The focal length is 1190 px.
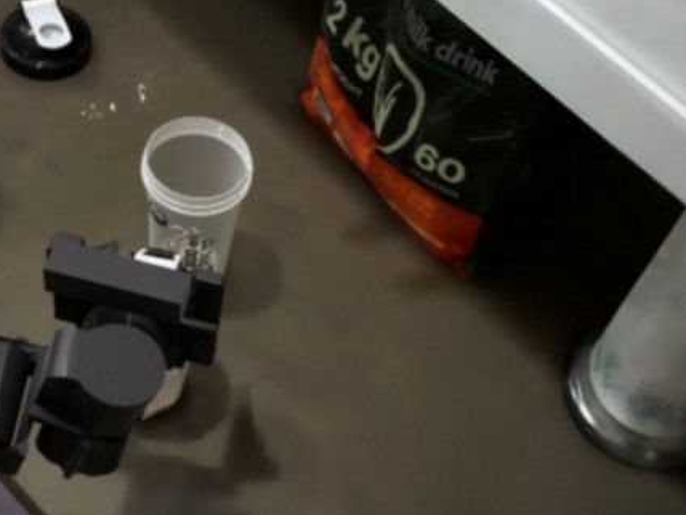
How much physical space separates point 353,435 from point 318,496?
0.228 ft

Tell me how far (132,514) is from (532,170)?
49.7cm

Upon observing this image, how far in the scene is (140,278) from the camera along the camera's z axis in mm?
776

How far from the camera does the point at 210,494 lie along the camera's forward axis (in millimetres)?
1044

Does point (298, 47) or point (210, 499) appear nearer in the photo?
point (210, 499)

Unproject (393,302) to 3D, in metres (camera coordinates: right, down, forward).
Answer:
(0.050, 0.045, 1.188)

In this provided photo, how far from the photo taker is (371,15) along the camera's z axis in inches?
45.96

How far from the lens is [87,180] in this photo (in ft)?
3.966

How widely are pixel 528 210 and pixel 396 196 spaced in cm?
14.4

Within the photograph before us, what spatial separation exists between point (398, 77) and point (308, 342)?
0.265 metres

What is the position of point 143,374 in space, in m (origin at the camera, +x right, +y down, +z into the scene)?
(-0.124, 0.073, 0.748)

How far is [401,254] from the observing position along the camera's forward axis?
4.012ft

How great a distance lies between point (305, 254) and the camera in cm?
120.3

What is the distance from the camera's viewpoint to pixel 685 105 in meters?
0.700

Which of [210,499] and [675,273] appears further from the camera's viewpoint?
[210,499]

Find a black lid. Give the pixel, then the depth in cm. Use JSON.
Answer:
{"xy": [26, 42], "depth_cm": 125.6}

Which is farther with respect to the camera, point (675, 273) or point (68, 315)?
point (675, 273)

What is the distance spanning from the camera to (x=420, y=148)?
3.697 ft
